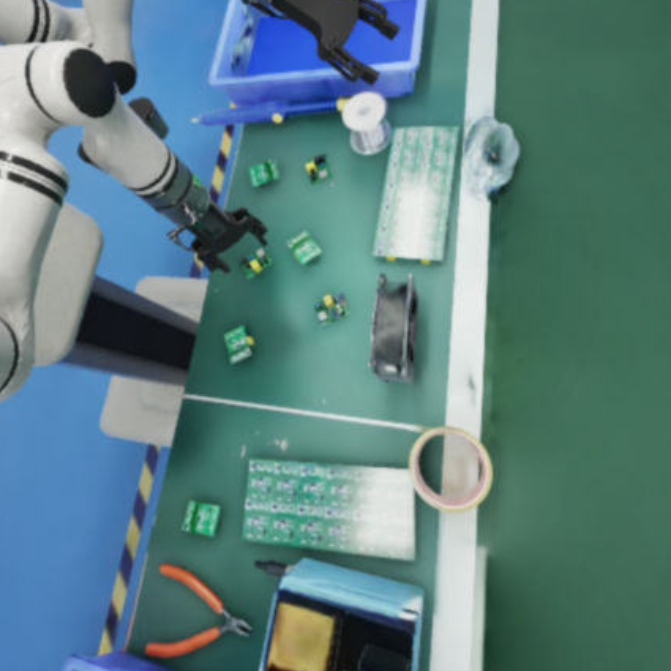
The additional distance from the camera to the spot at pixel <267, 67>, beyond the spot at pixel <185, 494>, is 13.7 cm.
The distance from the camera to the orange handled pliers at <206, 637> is 59.0 cm.
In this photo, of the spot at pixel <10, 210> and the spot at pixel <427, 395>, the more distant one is the spot at pixel <427, 395>.
